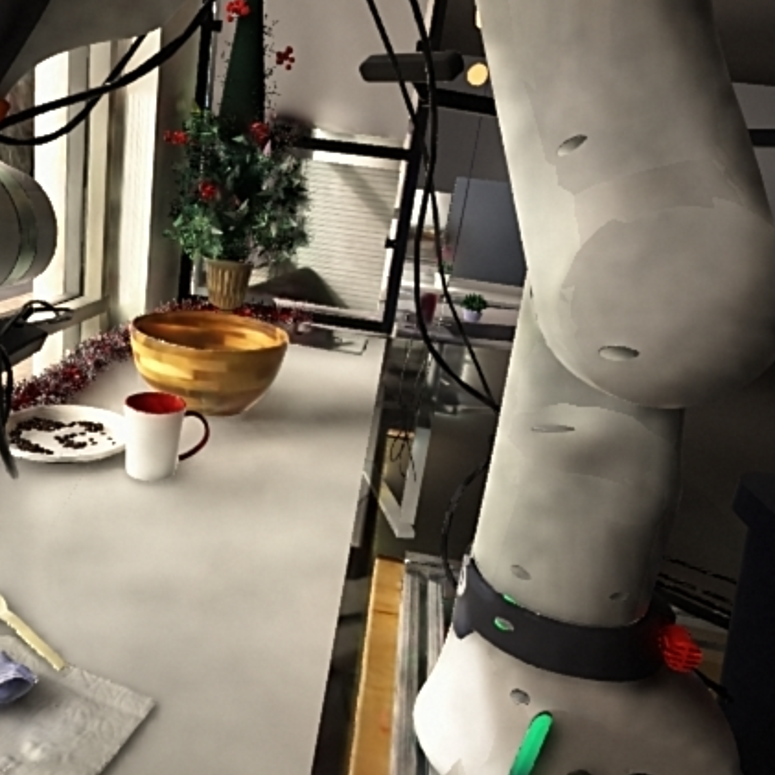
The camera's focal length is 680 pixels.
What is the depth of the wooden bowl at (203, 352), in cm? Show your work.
Physical span: about 26.2 cm
Edges: (136, 363), (281, 363)
Span in pixels = 281 - 136 = 145 px
Depth = focal length * physical span / span in pixels = 680 * 26.2 / 145 = 122.9 cm
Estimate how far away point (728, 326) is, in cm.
27.1
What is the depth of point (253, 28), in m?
1.608
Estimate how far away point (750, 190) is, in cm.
29.1
